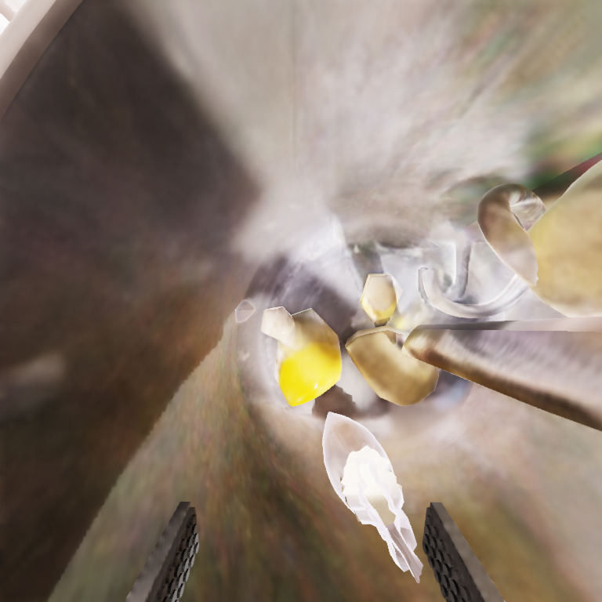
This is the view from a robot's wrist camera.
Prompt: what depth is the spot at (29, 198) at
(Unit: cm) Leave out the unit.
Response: 6.4

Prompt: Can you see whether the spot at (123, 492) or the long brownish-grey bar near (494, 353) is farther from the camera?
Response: long brownish-grey bar near (494, 353)

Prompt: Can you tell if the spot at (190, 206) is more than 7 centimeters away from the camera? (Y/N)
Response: Y.

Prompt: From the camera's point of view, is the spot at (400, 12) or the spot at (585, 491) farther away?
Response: spot at (585, 491)

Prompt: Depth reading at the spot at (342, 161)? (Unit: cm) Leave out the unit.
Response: 24.0

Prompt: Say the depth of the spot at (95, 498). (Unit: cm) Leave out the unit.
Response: 9.5

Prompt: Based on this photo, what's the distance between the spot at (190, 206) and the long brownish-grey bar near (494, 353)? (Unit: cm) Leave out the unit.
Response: 22.8

